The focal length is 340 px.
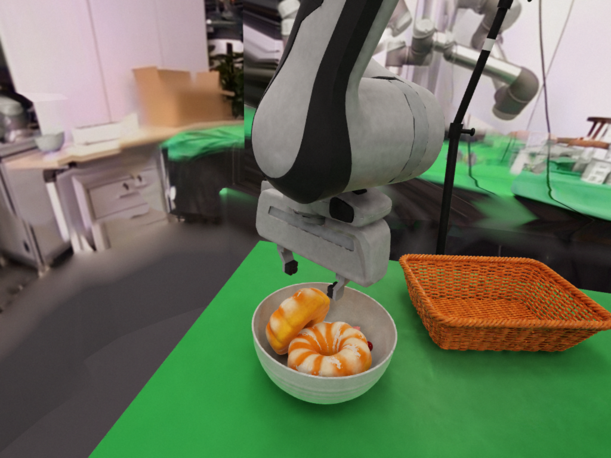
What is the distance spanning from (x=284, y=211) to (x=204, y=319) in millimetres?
286

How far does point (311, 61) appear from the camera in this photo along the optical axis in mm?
220

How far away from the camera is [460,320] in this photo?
0.510m

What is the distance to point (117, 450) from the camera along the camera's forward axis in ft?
1.295

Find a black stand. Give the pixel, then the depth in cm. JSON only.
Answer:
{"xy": [490, 38], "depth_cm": 81.0}

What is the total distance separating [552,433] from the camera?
45.0cm

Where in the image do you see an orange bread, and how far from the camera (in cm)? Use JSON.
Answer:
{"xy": [300, 306], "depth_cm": 46.8}

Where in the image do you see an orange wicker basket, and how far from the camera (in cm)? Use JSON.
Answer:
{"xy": [480, 333], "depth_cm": 53.5}

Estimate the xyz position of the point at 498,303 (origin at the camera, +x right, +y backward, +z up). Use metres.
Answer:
(0.394, -0.700, -0.153)

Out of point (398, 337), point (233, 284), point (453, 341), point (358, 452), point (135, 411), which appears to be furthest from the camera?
point (233, 284)

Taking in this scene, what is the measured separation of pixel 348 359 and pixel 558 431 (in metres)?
0.303

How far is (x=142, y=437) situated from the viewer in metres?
0.410

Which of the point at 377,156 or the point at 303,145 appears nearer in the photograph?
the point at 303,145

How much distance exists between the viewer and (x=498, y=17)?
788mm

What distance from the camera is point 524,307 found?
69.4cm

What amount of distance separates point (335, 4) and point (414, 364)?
51.2 centimetres

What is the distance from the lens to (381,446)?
16.45 inches

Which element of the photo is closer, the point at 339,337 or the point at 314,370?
the point at 314,370

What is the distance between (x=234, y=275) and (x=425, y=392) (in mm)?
437

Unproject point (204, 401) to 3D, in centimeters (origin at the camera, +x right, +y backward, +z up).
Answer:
(-13.5, -45.9, -23.1)
